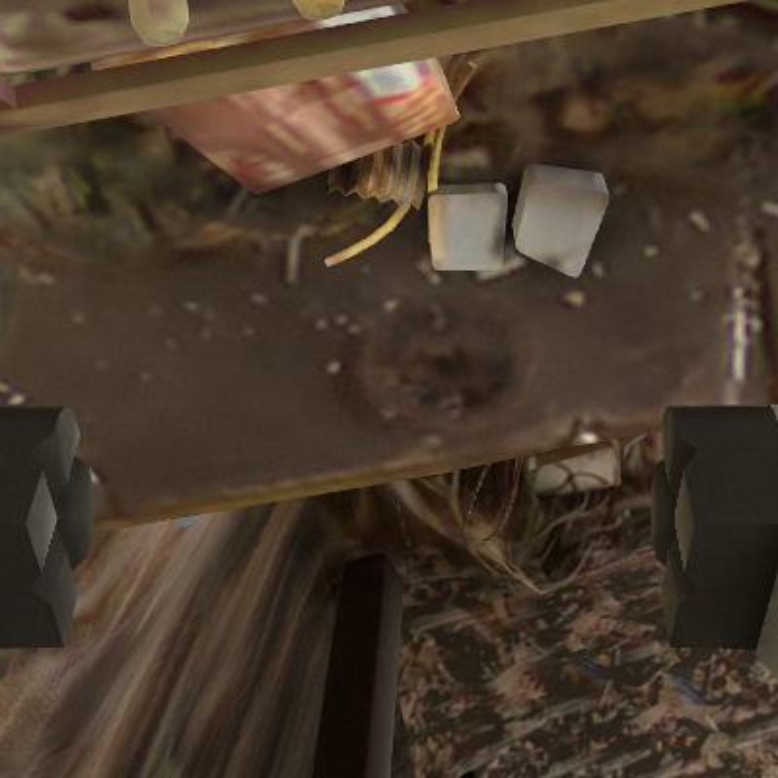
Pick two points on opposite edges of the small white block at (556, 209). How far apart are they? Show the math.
Real span: about 2.1 cm
Edge pixels: (538, 260), (572, 169)
Span in pixels = sqrt((572 - 538)^2 + (260 - 169)^2) = 97 px
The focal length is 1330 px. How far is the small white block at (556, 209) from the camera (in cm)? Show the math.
Depth = focal length * real span / span in pixels = 1330 * 2.1 / 97 = 28.8 cm
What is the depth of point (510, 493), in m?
0.785
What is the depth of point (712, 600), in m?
0.121
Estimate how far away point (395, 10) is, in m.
0.215
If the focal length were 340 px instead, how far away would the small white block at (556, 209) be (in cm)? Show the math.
Depth = focal length * real span / span in pixels = 340 * 2.1 / 97 = 7.4 cm
